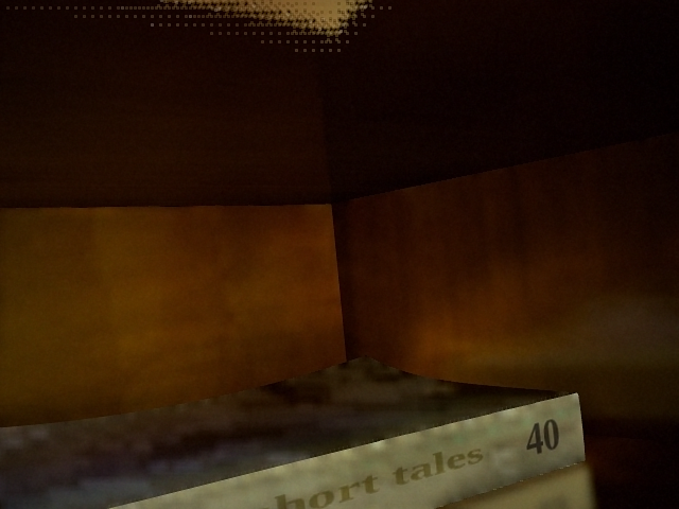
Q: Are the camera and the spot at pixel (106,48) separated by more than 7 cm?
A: yes
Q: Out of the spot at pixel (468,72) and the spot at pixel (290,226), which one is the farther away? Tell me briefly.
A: the spot at pixel (290,226)
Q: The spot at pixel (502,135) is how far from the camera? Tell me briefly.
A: About 22.6 cm from the camera.
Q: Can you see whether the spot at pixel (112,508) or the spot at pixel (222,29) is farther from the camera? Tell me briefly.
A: That would be the spot at pixel (112,508).
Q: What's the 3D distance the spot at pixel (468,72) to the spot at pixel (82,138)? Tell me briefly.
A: My estimate is 8.4 cm.
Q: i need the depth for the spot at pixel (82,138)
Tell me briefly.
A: I'd say 17.5 cm.
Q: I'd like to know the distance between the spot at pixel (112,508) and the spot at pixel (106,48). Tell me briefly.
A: They're about 9.4 cm apart.
